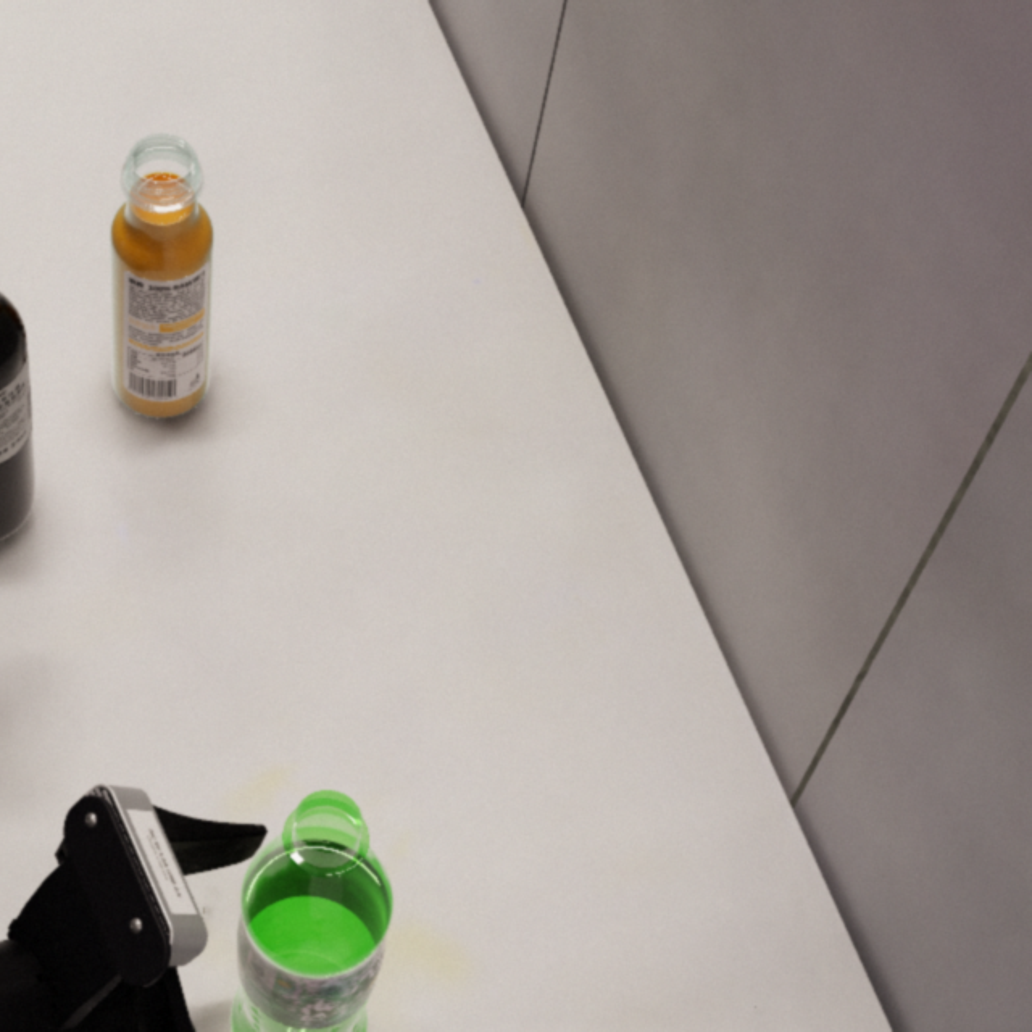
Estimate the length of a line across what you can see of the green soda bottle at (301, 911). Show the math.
True size ≈ 6.2 cm
Edges: (240, 907), (391, 919)
Size in the image = √((391 - 240)² + (919 - 907)²) = 151 px
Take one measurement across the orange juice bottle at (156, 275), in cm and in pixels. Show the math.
True size ≈ 5.3 cm
Edges: (109, 275), (212, 275)
Size in the image = 212 - 109 = 103 px
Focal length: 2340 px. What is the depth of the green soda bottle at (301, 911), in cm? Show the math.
Depth = focal length × true size / size in the image = 2340 × 6.2 / 151 = 96.1 cm
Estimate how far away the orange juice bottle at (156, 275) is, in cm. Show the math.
Depth = focal length × true size / size in the image = 2340 × 5.3 / 103 = 120.4 cm
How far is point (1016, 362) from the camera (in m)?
0.87
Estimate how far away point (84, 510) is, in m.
1.26
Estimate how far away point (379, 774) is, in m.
1.18
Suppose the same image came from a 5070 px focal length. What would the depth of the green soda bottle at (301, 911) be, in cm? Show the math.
Depth = focal length × true size / size in the image = 5070 × 6.2 / 151 = 208.2 cm
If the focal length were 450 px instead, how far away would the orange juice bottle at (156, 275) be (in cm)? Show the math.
Depth = focal length × true size / size in the image = 450 × 5.3 / 103 = 23.2 cm
